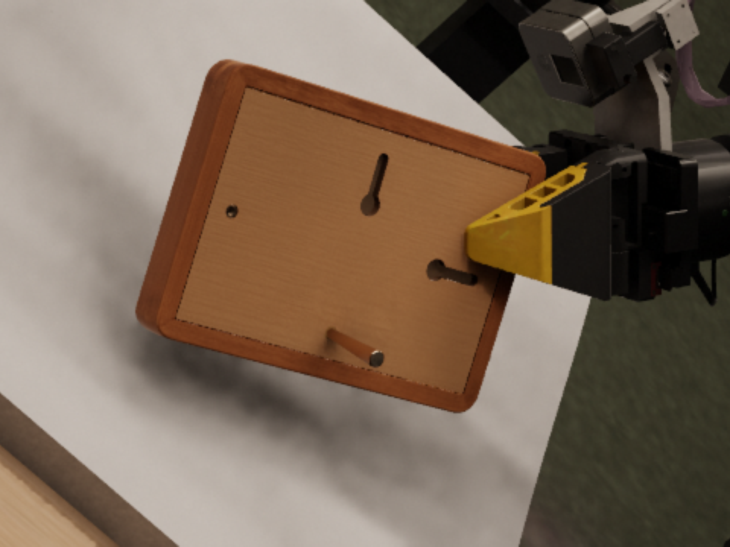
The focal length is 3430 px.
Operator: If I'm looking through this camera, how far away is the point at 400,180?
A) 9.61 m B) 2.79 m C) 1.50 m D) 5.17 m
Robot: C) 1.50 m
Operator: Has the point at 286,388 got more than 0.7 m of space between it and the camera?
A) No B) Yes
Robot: B) Yes
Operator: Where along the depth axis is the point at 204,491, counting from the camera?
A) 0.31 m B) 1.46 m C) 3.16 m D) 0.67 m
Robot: B) 1.46 m
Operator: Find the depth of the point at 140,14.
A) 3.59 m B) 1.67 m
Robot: B) 1.67 m
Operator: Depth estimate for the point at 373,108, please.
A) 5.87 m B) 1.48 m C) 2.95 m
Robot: B) 1.48 m
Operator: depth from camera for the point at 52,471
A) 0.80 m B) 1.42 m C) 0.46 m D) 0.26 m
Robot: B) 1.42 m
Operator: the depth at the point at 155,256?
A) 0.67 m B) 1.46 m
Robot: B) 1.46 m
